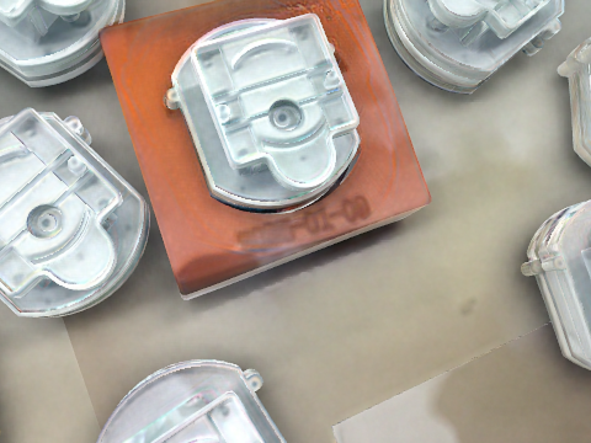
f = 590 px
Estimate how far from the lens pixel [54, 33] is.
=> Around 0.21m.
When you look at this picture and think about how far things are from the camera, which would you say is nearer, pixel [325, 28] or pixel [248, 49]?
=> Pretty sure it's pixel [248, 49].
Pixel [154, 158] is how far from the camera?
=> Looks like 0.21m.
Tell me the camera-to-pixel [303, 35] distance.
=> The camera is 0.20m from pixel [303, 35].
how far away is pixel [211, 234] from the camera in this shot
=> Depth: 0.21m.
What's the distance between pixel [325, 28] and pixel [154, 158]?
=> Estimated: 0.08m.
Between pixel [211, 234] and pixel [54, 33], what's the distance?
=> Just about 0.10m.
